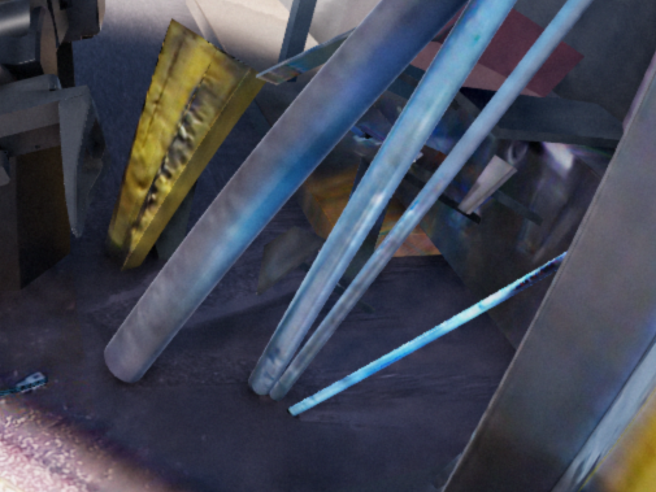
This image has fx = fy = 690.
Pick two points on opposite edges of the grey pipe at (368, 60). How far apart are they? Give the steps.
Actual size ≈ 4.8 cm
Edges: (345, 40), (393, 81)
Size in pixels = sqrt((393 - 345)^2 + (81 - 40)^2) = 63 px
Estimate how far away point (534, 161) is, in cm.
81.1
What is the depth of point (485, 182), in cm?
72.9
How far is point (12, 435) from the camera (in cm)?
56.7
